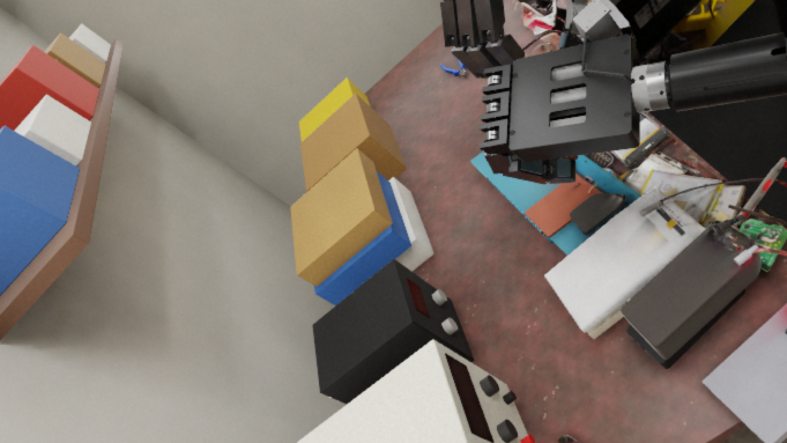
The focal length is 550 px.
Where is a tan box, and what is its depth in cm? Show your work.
Pixel: (319, 241)
Endpoints: (294, 254), (379, 181)
Size in the image = √((379 - 294)² + (254 - 181)²) = 112 px
Actual size ≈ 18.5 cm
Distance = focal length · actual size / size in the image = 550 · 18.5 / 112 = 90.8 cm
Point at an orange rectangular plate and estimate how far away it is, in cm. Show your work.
Pixel: (565, 196)
Endpoints: (536, 225), (590, 183)
Size in the image = √((590 - 536)² + (225 - 183)²) = 68 px
Actual size ≈ 9.5 cm
Distance = focal length · actual size / size in the image = 550 · 9.5 / 68 = 76.8 cm
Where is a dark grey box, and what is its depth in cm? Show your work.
Pixel: (678, 304)
Endpoints: (638, 344), (748, 237)
Size in the image = √((748 - 638)² + (344 - 237)²) = 153 px
Actual size ≈ 16.2 cm
Distance = focal length · actual size / size in the image = 550 · 16.2 / 153 = 58.2 cm
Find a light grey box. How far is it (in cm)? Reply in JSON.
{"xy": [756, 390], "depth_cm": 52.5}
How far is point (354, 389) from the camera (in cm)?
72.0
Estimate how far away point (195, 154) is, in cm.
169.6
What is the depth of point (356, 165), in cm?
94.6
